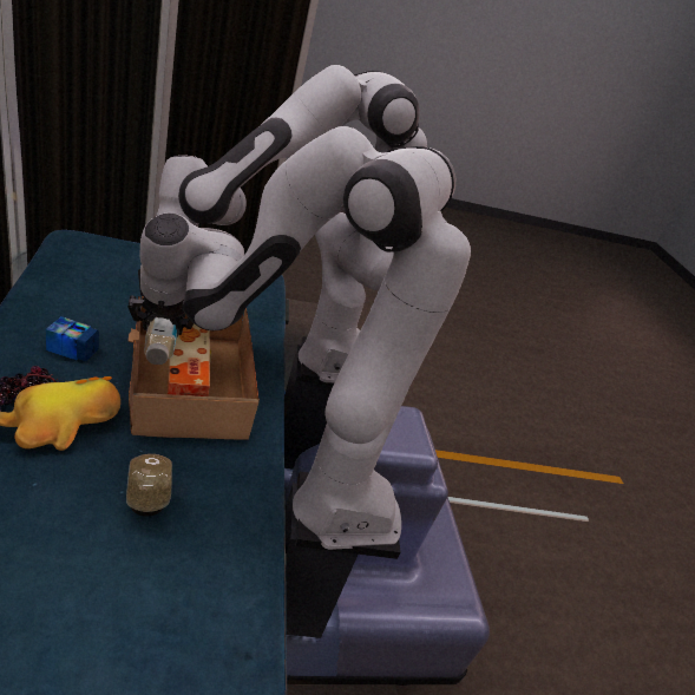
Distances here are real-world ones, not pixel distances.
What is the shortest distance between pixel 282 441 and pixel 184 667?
0.528 metres

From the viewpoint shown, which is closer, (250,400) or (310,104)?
(310,104)

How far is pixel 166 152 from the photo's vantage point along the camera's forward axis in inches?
90.40

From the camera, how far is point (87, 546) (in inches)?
40.11

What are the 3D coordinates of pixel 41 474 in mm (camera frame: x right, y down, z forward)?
(-569, 237, 1110)

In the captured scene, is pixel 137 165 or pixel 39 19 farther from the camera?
pixel 137 165

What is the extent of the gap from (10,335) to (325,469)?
839 mm

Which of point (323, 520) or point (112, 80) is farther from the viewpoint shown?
point (112, 80)

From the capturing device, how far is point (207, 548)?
1077 mm

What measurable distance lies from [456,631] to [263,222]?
3.697 ft

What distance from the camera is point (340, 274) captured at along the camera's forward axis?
1454 mm

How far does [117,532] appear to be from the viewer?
105.5 cm

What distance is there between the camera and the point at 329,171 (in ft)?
2.784

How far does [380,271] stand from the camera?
4.366 feet

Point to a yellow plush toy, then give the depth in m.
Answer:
(87, 397), 1.188 m

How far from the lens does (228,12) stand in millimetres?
2077

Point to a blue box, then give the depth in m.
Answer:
[72,336], 1.348 m

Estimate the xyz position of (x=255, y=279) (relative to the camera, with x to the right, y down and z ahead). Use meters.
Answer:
(-0.147, -0.109, 0.958)

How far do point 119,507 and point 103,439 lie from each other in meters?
0.178
